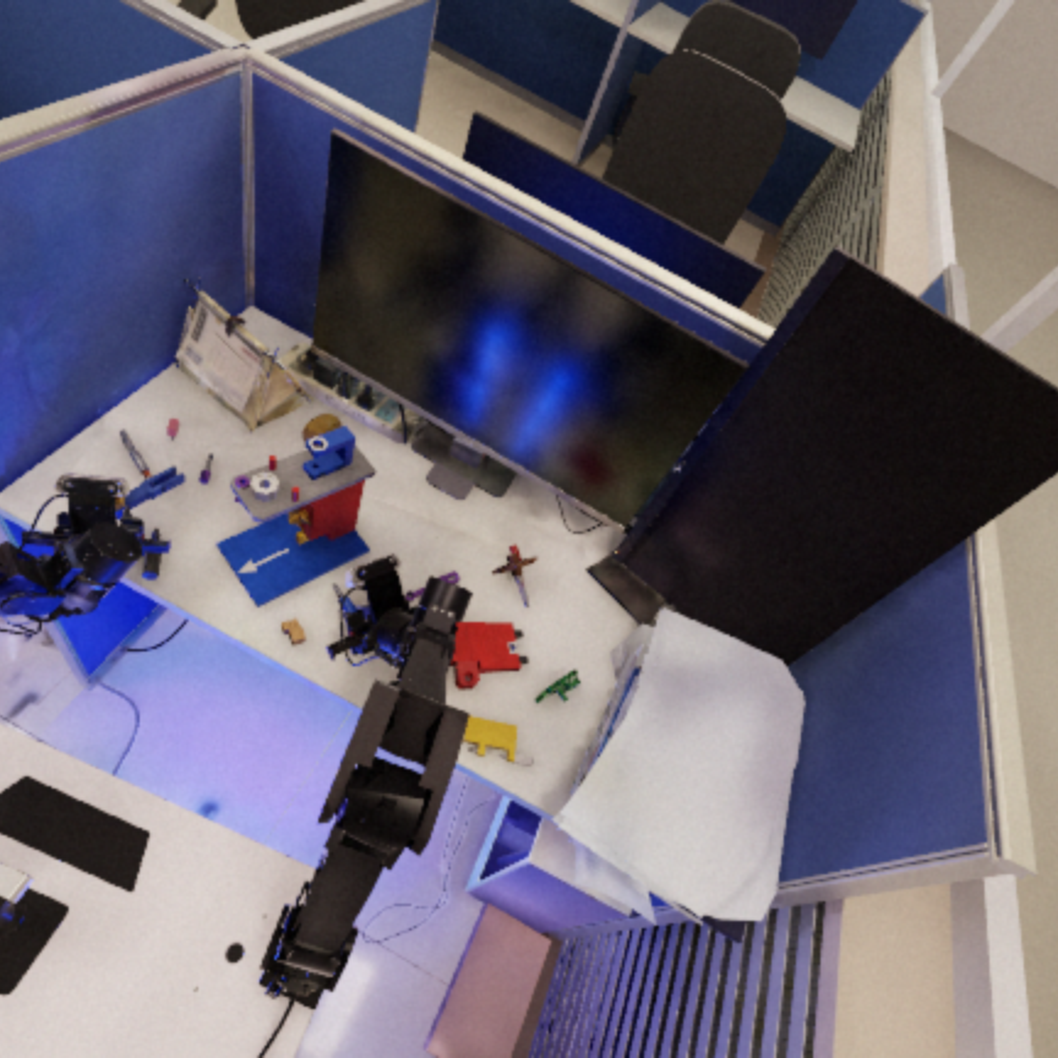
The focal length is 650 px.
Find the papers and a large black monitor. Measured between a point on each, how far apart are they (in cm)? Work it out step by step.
Papers: at (684, 767), depth ≈ 89.4 cm
Large black monitor: at (446, 346), depth ≈ 98.3 cm
Offset in the image plane ≈ 69.1 cm
Depth offset = 98.3 − 89.4 = 8.9 cm
Distance = √(offset in the image plane² + depth offset²) = √(69.1² + 8.9²) = 69.7 cm
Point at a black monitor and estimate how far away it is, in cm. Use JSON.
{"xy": [944, 434], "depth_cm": 75.6}
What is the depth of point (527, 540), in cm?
118.7
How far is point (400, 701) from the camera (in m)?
0.529
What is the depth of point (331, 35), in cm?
110.8
